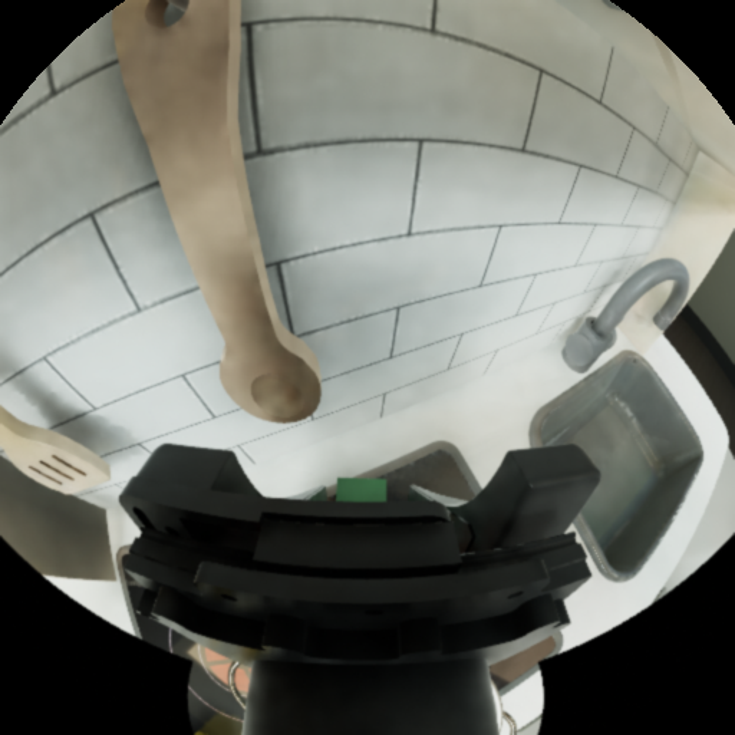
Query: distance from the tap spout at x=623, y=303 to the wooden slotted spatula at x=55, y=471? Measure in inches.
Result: approx. 15.1 inches
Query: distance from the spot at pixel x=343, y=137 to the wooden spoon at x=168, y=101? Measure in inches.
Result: approx. 2.0 inches
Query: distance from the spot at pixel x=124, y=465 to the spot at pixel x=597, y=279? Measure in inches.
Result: approx. 15.2 inches
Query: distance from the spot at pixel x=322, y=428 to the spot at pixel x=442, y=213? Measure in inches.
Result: approx. 5.9 inches
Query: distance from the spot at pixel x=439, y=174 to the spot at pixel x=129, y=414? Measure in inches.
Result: approx. 6.4 inches
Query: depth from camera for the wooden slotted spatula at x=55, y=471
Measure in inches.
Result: approx. 3.0 inches
